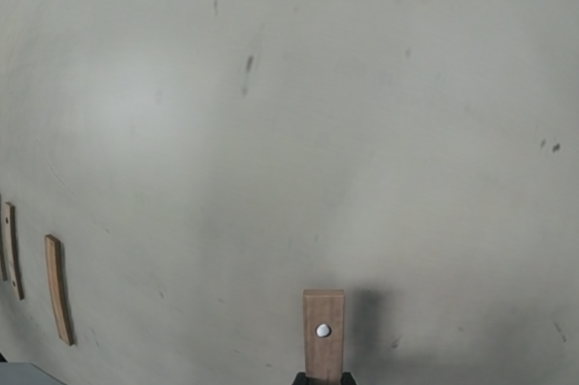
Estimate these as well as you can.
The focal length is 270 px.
**Question:** how far should the hand go to the side and up or down to be in front of the brown wooden stick near (x=55, y=294)
Reply in plain English.
**Answer:** In the plane normal to the approach direction, the tool must move to align with the brown wooden stick near (x=55, y=294) by 234mm to the left and 10mm up.

**Question:** How much does the wrist need to advance for the fingertips to be even with the brown wooden stick near (x=55, y=294)? Reply in plain English.
**Answer:** The brown wooden stick near (x=55, y=294) lies ahead of the gripper tips, along the gripper axis, by 20mm.

